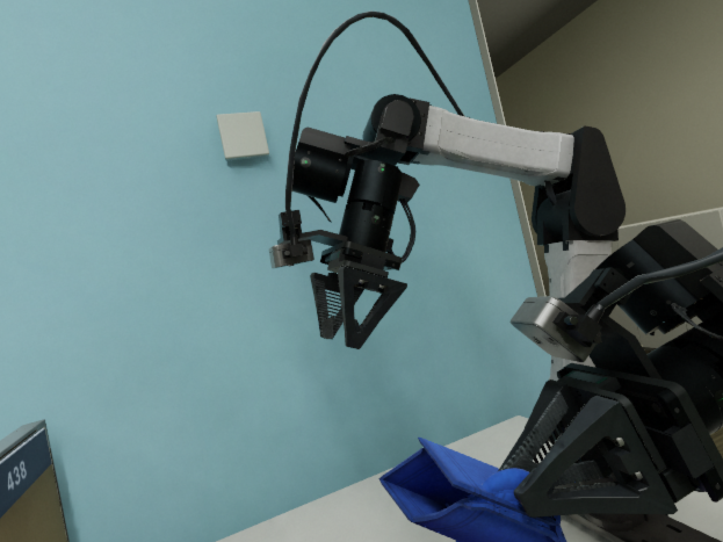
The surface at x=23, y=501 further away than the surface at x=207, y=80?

Nope.

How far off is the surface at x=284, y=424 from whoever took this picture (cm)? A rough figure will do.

75 cm.

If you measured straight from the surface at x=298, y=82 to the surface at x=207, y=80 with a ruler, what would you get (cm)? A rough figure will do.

17 cm.

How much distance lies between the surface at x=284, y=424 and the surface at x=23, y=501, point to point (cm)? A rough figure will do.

37 cm.

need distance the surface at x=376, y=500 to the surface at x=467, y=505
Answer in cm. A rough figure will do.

51 cm.

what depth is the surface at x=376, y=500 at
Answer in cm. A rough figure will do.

71 cm.

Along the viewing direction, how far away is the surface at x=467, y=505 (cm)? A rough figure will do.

26 cm.

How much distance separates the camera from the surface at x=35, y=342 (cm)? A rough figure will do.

62 cm.

